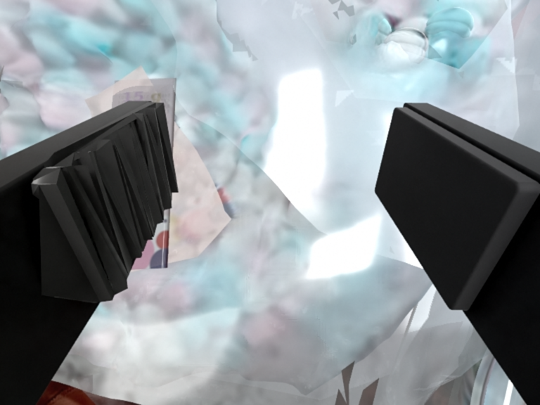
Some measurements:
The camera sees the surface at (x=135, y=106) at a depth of 3in.
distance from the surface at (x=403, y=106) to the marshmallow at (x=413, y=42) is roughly 5in
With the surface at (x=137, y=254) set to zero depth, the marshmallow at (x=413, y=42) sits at 4in.
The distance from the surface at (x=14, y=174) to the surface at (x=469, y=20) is 9in.
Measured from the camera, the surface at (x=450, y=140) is 2in away.
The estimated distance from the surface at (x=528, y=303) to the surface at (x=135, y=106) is 3in.
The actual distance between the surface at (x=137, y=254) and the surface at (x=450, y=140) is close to 3in.
